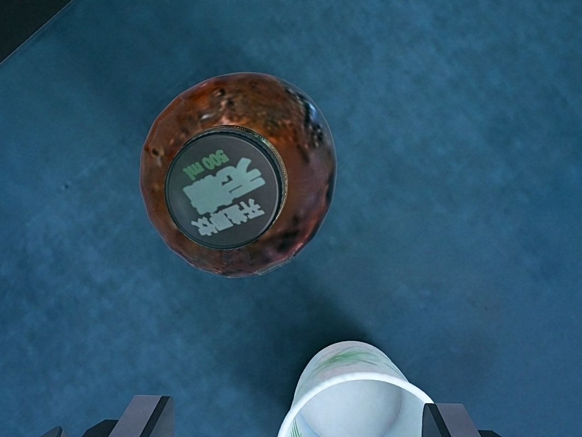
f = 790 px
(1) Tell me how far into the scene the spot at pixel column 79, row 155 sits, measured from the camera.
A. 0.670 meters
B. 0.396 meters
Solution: B. 0.396 meters
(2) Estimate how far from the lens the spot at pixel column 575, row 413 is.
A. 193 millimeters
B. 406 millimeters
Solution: B. 406 millimeters
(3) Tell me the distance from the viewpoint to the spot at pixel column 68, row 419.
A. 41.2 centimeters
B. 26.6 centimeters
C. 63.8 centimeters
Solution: A. 41.2 centimeters
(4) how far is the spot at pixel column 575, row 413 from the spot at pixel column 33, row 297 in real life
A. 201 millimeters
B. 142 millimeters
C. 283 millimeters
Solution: C. 283 millimeters
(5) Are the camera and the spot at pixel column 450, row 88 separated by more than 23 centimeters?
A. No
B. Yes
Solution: B. Yes
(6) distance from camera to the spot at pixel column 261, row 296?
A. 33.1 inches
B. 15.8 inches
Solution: B. 15.8 inches
